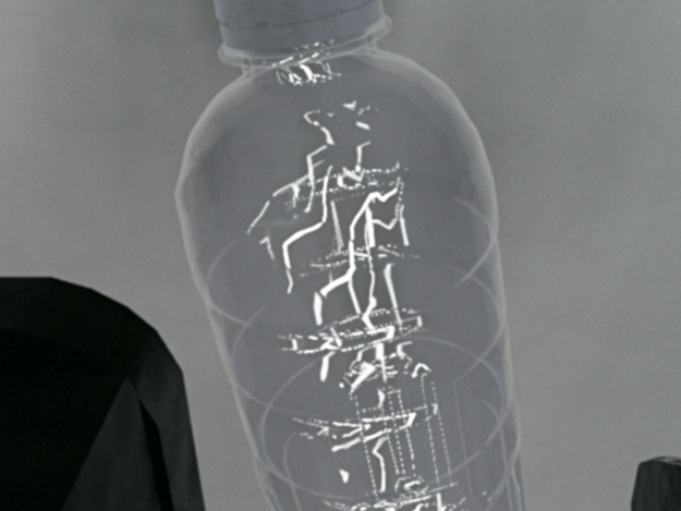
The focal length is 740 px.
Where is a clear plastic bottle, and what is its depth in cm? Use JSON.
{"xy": [324, 241], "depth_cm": 12.5}
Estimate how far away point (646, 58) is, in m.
0.181
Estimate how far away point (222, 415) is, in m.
0.224
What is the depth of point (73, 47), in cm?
17.3
